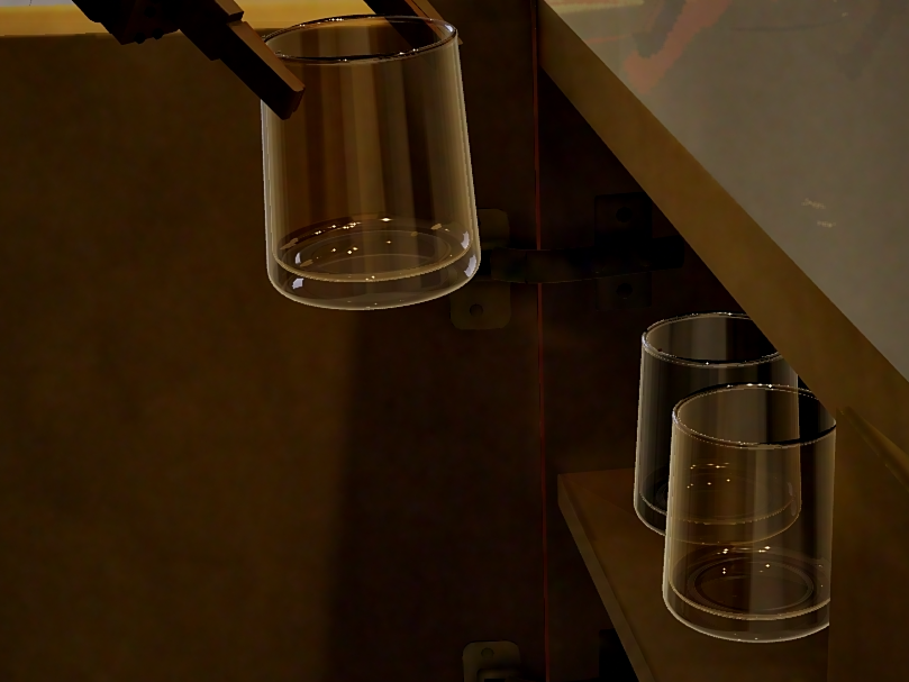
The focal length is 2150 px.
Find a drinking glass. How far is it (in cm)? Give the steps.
Location: (329, 181)
Edge pixels: (263, 167), (469, 155)
Span in the image = sqrt((469 - 263)^2 + (167 - 155)^2) = 206 px
True span: about 7.3 cm
Distance = focal length * true span / span in the image = 2150 * 7.3 / 206 = 76.2 cm
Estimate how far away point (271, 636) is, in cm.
111.5
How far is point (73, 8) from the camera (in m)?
1.01
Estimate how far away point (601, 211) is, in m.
1.02
